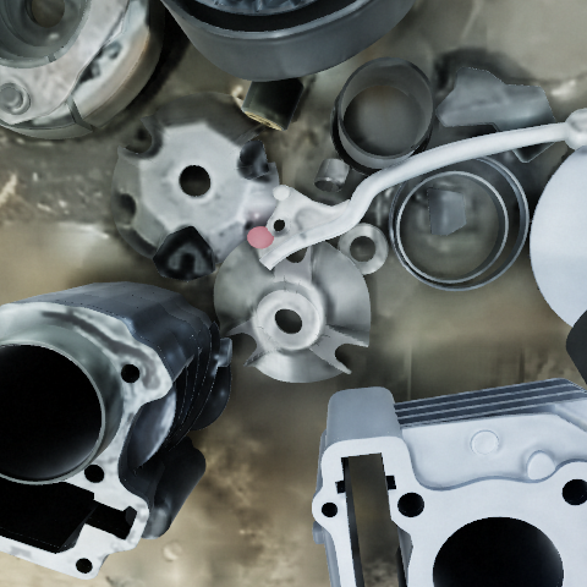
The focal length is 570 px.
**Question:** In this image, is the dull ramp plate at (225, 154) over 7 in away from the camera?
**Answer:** Yes

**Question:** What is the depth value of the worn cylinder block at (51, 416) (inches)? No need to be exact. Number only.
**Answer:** 11

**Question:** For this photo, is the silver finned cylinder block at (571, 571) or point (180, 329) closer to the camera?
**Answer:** silver finned cylinder block at (571, 571)

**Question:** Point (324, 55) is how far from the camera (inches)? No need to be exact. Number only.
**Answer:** 10

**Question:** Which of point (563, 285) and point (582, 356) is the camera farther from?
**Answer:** point (563, 285)

